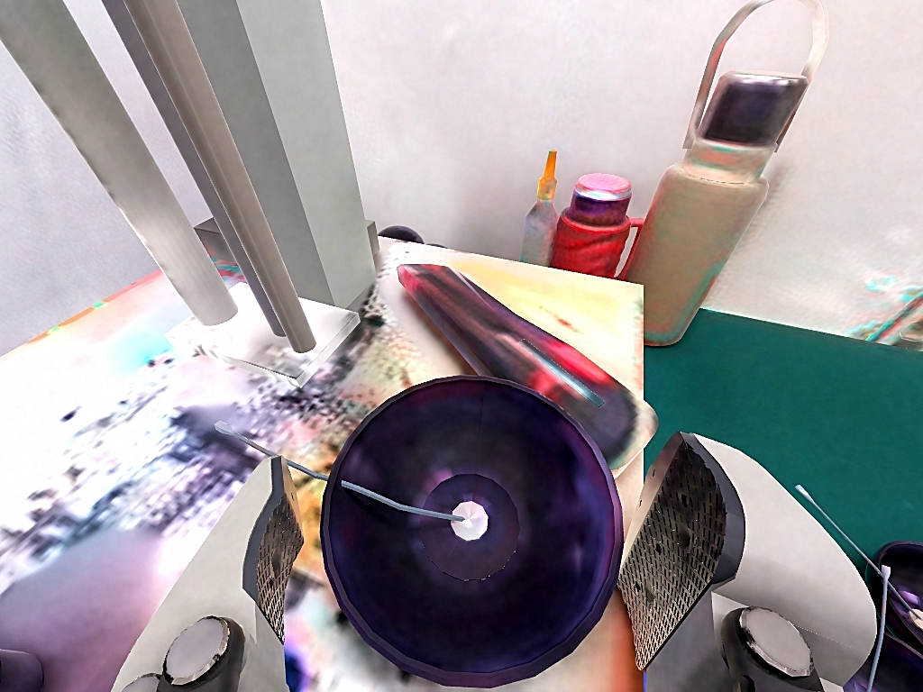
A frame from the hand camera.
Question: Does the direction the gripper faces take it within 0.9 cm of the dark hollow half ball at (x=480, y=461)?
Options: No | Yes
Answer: No

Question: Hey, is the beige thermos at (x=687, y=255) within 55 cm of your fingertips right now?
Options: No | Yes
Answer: Yes

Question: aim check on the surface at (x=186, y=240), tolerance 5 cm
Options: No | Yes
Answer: No

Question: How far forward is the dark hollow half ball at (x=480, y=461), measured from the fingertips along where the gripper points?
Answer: 1.0 cm

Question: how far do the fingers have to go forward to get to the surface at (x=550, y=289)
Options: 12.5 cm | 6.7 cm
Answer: 12.5 cm

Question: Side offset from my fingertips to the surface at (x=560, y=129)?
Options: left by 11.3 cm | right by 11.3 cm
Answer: right by 11.3 cm

